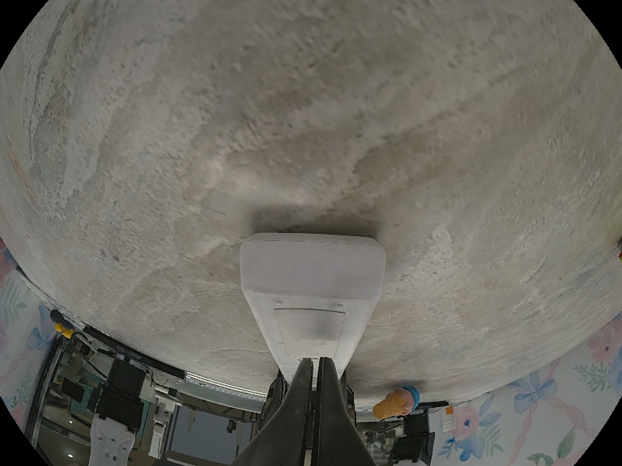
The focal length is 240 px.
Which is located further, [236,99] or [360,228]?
[360,228]

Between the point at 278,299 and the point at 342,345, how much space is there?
4.9 centimetres

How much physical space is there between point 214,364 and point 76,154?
0.248 meters

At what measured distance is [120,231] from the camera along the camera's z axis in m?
0.094

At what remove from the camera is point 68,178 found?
73 mm

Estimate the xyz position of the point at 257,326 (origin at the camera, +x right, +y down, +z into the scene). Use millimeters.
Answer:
(-34, 59, 143)

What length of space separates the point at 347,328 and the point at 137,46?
0.396ft

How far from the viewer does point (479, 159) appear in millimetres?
60

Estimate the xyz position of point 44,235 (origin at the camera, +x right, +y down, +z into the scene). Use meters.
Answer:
(-0.211, 0.002, 0.108)

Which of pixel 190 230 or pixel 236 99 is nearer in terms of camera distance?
pixel 236 99

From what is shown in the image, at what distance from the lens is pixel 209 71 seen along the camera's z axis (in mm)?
50

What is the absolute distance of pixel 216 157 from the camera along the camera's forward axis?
6.8cm

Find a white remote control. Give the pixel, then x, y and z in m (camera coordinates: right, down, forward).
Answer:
[317,258], at (0.002, 0.008, 0.073)

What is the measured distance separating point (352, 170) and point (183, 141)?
0.173 ft

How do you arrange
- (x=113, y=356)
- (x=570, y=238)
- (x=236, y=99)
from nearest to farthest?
1. (x=236, y=99)
2. (x=570, y=238)
3. (x=113, y=356)

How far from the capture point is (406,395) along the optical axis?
231 millimetres

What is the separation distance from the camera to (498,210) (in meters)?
0.072

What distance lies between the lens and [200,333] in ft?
0.546
